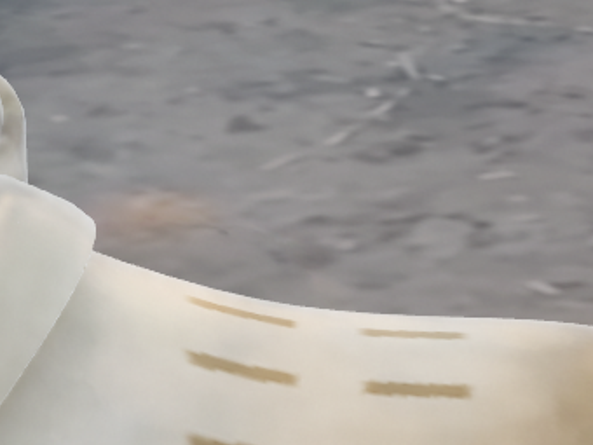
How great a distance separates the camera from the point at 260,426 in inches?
20.66

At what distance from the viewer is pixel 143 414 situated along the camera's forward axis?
0.520m

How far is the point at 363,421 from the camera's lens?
529mm

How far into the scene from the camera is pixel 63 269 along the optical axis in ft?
1.724

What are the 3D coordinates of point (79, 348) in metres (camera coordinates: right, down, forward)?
(-0.033, 0.019, 0.523)

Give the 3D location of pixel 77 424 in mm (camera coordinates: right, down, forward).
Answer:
(-32, 30, 516)

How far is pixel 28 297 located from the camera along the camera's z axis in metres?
0.518

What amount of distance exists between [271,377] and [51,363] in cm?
3.5

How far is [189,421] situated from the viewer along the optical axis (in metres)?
0.522

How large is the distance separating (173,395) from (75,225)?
0.032 metres

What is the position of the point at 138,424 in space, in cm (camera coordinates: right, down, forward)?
(-2.3, 3.0, 51.9)

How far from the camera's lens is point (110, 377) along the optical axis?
0.522 meters

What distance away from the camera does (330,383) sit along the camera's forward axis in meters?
0.535

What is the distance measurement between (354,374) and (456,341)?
0.021 m

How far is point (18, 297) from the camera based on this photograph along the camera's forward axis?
517 millimetres
